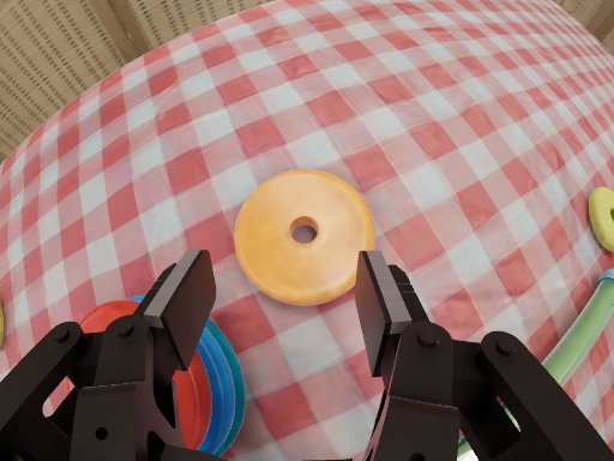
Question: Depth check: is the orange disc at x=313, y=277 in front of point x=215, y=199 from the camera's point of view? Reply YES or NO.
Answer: YES

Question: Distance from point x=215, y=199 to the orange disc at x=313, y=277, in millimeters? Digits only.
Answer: 91

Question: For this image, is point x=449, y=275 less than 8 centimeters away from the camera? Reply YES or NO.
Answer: NO

